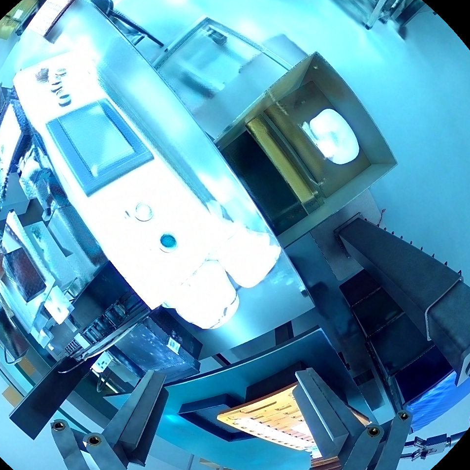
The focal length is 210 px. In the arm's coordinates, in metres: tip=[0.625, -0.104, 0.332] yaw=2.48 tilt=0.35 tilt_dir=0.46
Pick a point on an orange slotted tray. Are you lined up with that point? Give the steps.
Orange slotted tray: at (276, 411)
Going straight down, the gripper lands at: (250, 235)
Error right in the picture ≈ 0.079 m
Error up in the picture ≈ -0.264 m
Picture right, in the arm's axes = (cos(yaw), sin(yaw)) = (cos(2.48), sin(2.48)) = (-0.789, 0.614)
Picture up, in the arm's axes = (-sin(yaw), cos(yaw)) = (-0.614, -0.789)
Move = error right × picture right + error up × picture up = 0.079 × (-0.789, 0.614) + (-0.264) × (-0.614, -0.789) = (0.100, 0.257) m
New position = tip + move = (0.625, -0.104) + (0.100, 0.257) = (0.725, 0.153) m
Distance to move = √(0.100² + 0.257²) = 0.276 m
Lined up (within 0.02 m)? 0.276 ≥ 0.02, so no
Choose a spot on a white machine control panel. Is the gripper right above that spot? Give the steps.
White machine control panel: at (81, 147)
Going straight down, the gripper lands at: (250, 235)
Error right in the picture ≈ -0.313 m
Error up in the picture ≈ 0.201 m
Picture right, in the arm's axes = (cos(yaw), sin(yaw)) = (cos(2.48), sin(2.48)) = (-0.789, 0.614)
Picture up, in the arm's axes = (-sin(yaw), cos(yaw)) = (-0.614, -0.789)
Move = error right × picture right + error up × picture up = -0.313 × (-0.789, 0.614) + 0.201 × (-0.614, -0.789) = (0.124, -0.351) m
New position = tip + move = (0.625, -0.104) + (0.124, -0.351) = (0.749, -0.455) m
Distance to move = √(0.124² + (-0.351)²) = 0.372 m
Lined up (within 0.02 m)? 0.372 ≥ 0.02, so no
